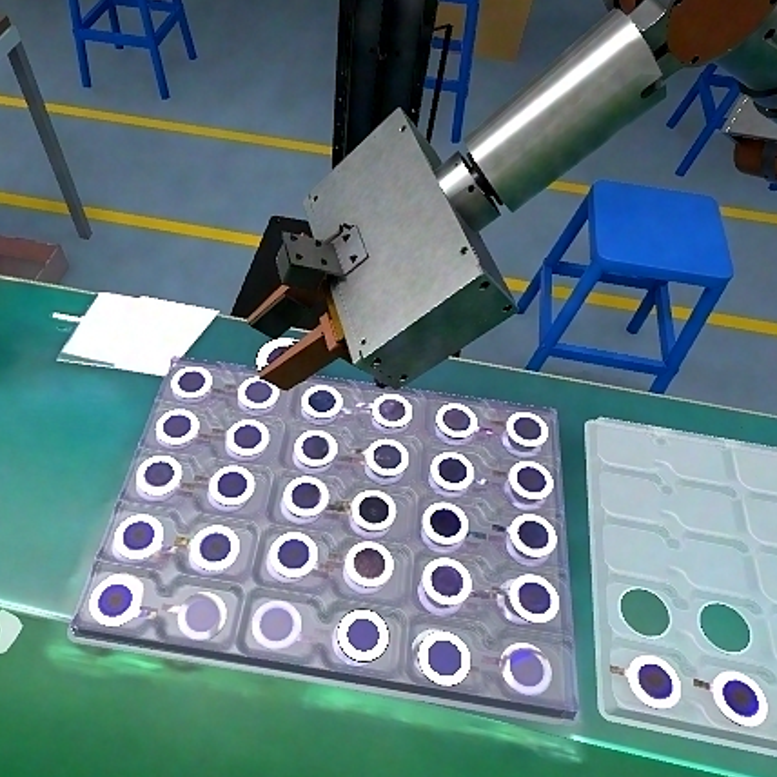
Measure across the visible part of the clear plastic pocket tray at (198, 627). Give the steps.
Physical size ~ 41.3 cm
Edge pixels: (120, 493), (567, 568)
Apparent size = sqrt((567 - 120)**2 + (568 - 493)**2) = 453 px
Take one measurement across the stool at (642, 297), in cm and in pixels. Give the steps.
Physical size ~ 41.2 cm
Edge pixels: (554, 246), (700, 330)
Apparent size = sqrt((700 - 554)**2 + (330 - 246)**2) = 168 px
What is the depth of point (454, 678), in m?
0.46
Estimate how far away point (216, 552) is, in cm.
51.2
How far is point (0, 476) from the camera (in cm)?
58.2
